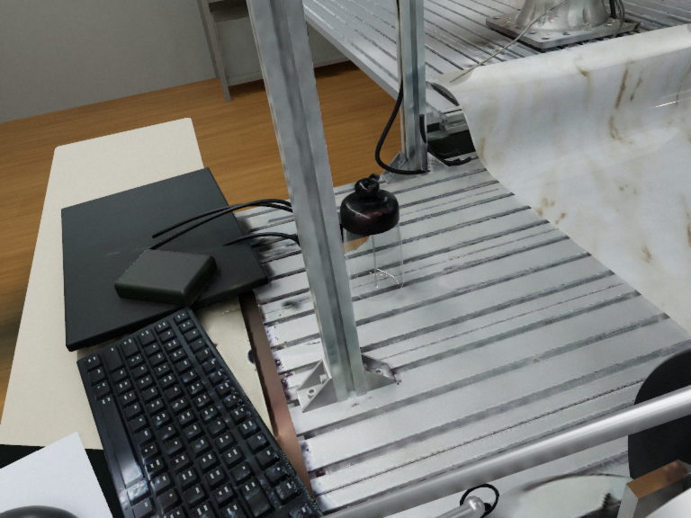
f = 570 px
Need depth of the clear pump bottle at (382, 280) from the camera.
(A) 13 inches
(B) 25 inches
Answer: B
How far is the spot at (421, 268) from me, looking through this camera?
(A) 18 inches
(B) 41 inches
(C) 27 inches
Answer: C
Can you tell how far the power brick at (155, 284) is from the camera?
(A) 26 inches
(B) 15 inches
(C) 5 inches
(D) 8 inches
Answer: A
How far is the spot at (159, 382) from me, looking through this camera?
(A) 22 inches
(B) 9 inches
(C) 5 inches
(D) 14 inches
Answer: A
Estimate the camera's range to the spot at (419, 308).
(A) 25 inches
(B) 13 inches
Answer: A
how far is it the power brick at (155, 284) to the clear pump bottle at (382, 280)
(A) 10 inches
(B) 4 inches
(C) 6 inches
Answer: A
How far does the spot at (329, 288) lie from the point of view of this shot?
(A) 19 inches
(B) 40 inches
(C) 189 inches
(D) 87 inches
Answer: A
